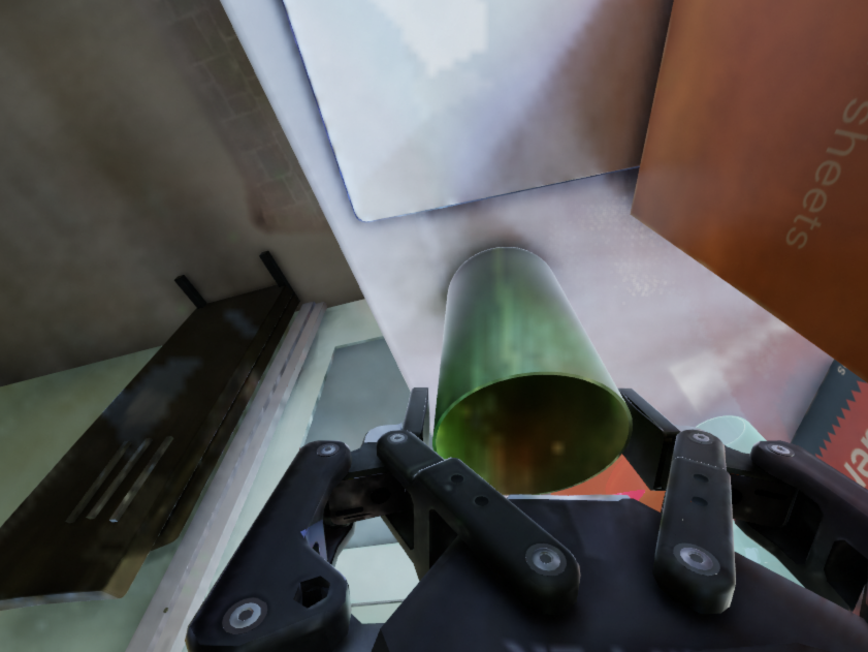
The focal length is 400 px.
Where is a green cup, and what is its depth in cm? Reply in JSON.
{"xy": [534, 431], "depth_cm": 18.2}
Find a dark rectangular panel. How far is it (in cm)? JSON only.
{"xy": [95, 529], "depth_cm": 67.0}
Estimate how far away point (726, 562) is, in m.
0.068
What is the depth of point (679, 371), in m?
0.256
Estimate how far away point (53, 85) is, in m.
0.914
